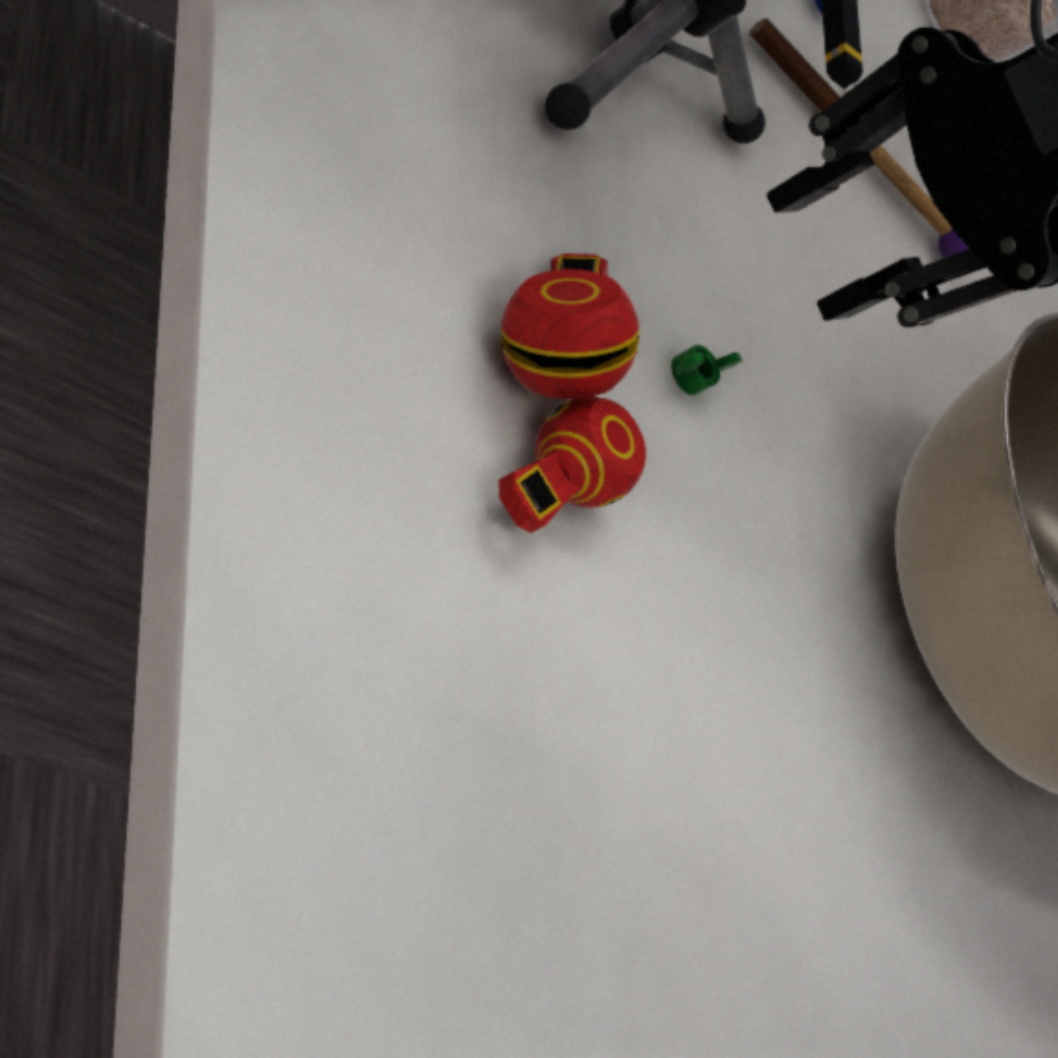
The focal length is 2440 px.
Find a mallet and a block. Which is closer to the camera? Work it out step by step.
Mallet: pixel (790, 63), depth: about 113.6 cm
Block: pixel (566, 348), depth: about 86.7 cm
Compare the depths: 86.7 < 113.6
Closer to the camera: block
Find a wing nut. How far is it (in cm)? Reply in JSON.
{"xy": [700, 373], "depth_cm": 98.6}
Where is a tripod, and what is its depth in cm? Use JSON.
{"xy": [640, 24], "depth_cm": 99.1}
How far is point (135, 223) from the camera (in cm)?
189.5
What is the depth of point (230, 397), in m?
0.786
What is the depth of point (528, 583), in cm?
86.0
